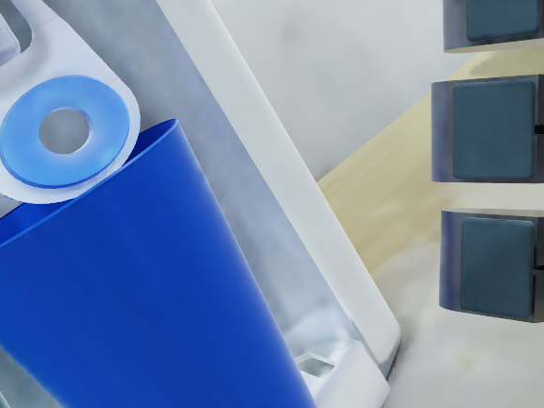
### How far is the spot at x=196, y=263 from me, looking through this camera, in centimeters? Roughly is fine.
17 cm.

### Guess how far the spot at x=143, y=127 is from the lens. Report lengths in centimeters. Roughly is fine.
24 cm.

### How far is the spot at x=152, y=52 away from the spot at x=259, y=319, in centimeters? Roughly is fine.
11 cm.

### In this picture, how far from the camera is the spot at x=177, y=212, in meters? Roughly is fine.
0.16 m.

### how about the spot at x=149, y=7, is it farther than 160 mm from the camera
Yes.

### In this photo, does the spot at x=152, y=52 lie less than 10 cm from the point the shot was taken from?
No.

